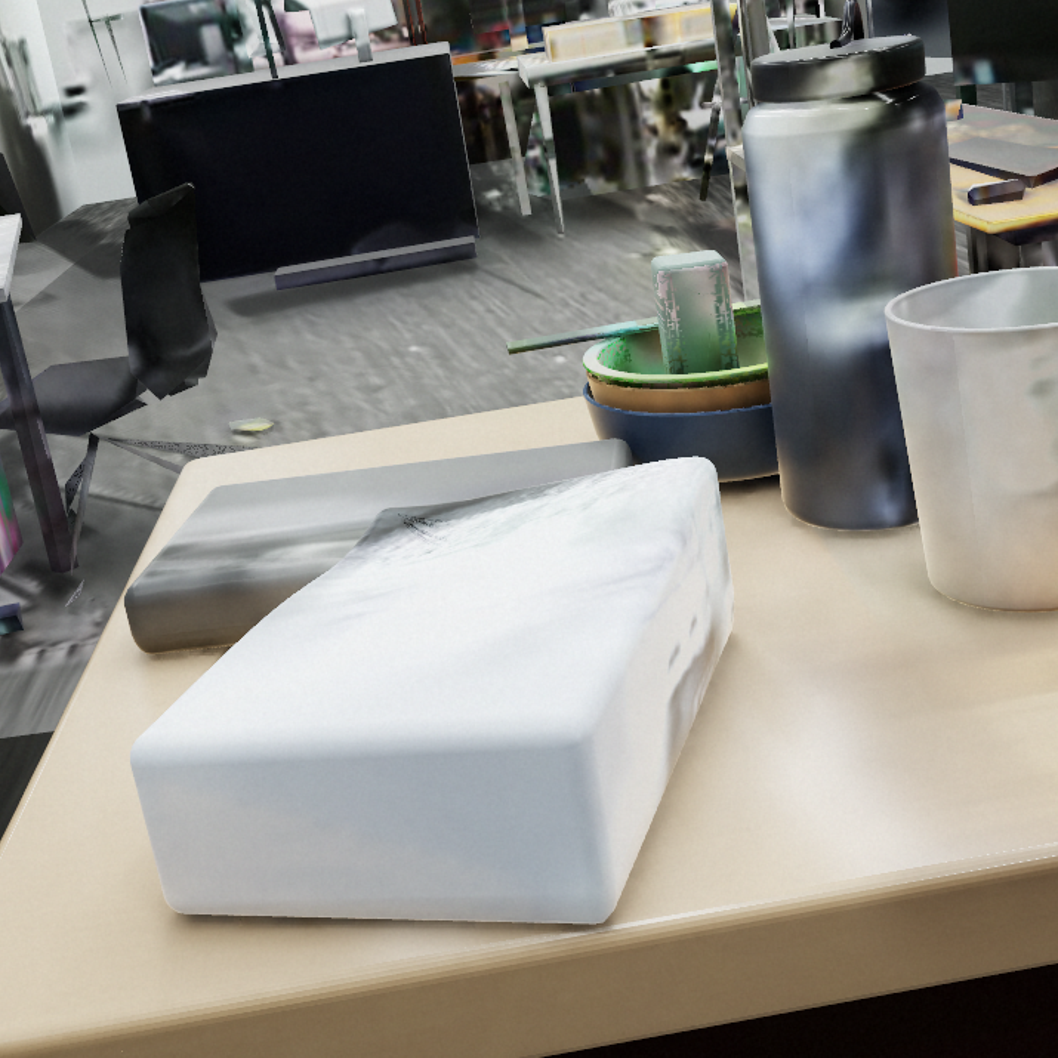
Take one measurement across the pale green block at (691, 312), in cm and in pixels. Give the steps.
Real size ~ 3.9 cm
Endpoints: (657, 317), (732, 308)
Apparent size = sqrt((732 - 657)**2 + (317 - 308)**2) = 76 px
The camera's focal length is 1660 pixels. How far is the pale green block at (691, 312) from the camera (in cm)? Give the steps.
Depth = focal length * real size / apparent size = 1660 * 3.9 / 76 = 85.2 cm
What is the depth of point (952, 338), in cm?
61.5
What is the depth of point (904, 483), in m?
0.741
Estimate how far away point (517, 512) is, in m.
0.641
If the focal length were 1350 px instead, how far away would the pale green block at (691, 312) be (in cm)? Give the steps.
Depth = focal length * real size / apparent size = 1350 * 3.9 / 76 = 69.3 cm
